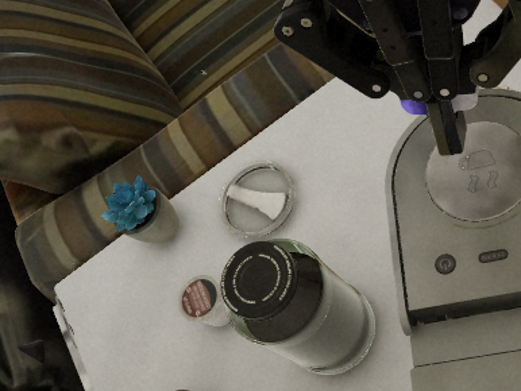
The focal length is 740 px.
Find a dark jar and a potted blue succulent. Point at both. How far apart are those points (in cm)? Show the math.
Dark jar: pixel (316, 309), depth ~ 59.2 cm
Potted blue succulent: pixel (135, 212), depth ~ 79.4 cm
Gap across the image ~ 22.2 cm
Depth gap = 79.4 - 59.2 = 20.2 cm
Distance = sqrt(gap across the image**2 + depth gap**2) = sqrt(22.2**2 + 20.2**2) = 30.0 cm
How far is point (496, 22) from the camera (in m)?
0.32
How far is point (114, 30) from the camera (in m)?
1.19
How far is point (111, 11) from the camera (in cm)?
127.1
